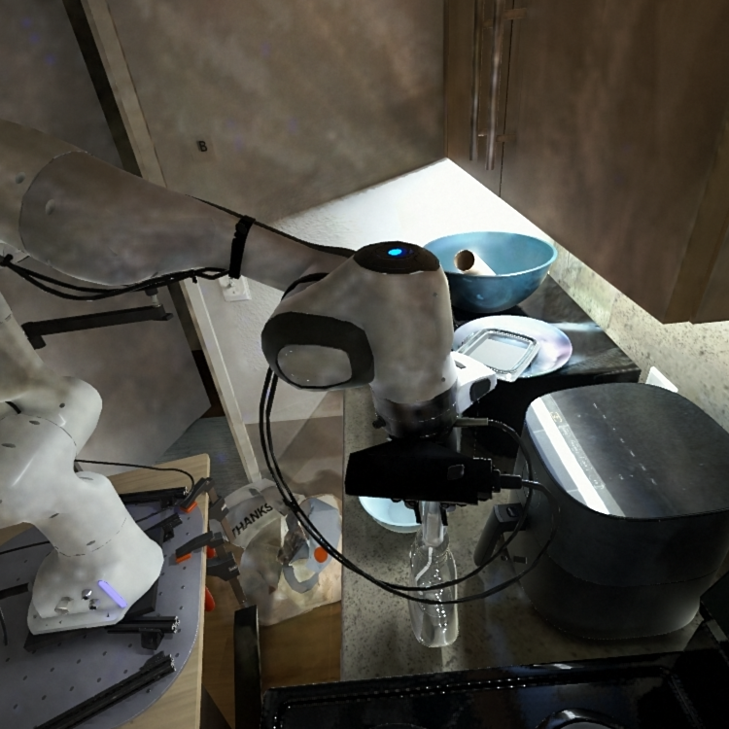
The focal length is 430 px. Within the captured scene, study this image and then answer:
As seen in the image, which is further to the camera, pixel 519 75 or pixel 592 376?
pixel 592 376

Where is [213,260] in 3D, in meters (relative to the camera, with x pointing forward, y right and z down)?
(0.473, -0.165, -0.113)

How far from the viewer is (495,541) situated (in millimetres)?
706

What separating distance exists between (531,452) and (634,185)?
0.415 meters

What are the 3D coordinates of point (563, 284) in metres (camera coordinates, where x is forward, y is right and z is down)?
(1.127, 0.518, -0.209)

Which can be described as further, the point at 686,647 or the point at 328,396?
the point at 328,396

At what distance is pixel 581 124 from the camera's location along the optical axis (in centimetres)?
39.9

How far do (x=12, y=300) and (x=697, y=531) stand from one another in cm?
205.9

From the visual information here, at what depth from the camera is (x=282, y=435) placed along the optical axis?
1.515m

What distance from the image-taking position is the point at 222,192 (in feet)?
3.515

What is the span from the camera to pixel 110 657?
731mm

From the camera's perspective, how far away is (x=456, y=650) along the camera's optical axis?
67.7 centimetres

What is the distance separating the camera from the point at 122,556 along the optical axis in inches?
29.20

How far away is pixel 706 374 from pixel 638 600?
350mm

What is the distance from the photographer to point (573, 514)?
1.826 feet

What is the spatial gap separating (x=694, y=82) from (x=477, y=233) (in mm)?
844

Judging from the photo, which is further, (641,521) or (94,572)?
(94,572)
